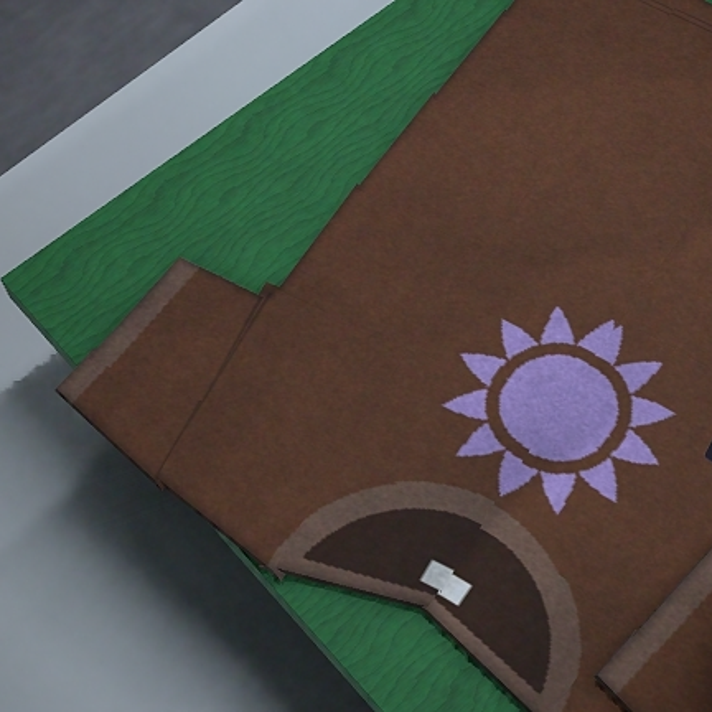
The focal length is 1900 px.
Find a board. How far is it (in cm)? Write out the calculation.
Location: (233, 216)
Endpoints: (51, 344), (474, 46)
Size in the image = sqrt((474 - 51)^2 + (344 - 46)^2) = 517 px
True size: about 29.0 cm
Distance from the camera = focal length * true size / size in the image = 1900 * 29.0 / 517 = 106.6 cm
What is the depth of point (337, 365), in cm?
97.6
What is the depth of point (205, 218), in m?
1.03
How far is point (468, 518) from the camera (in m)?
0.93
